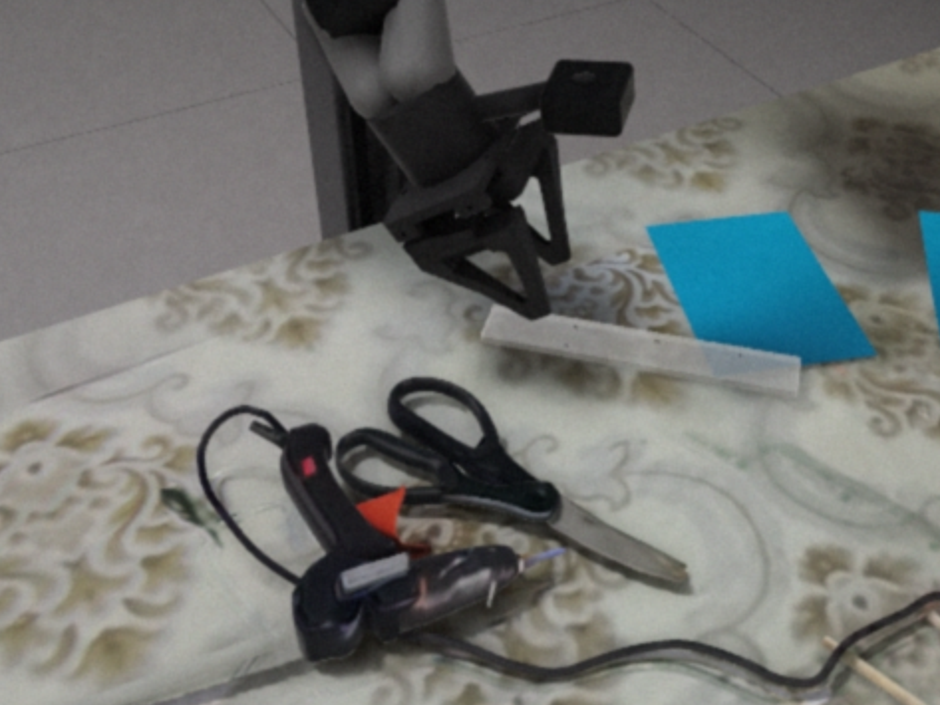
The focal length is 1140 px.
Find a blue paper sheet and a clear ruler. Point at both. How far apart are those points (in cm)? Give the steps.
Blue paper sheet: at (776, 282), depth: about 74.1 cm
Clear ruler: at (706, 360), depth: about 67.7 cm
Gap in the image plane: about 7.1 cm
Depth gap = 74.1 - 67.7 = 6.4 cm
Total distance = sqrt(gap in the image plane^2 + depth gap^2) = sqrt(7.1^2 + 6.4^2) = 9.6 cm
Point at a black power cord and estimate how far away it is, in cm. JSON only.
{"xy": [867, 628], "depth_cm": 53.7}
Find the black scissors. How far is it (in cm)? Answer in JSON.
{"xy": [493, 475], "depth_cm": 59.6}
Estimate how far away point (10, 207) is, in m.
1.98
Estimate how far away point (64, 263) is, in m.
1.88
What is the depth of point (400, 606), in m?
0.52
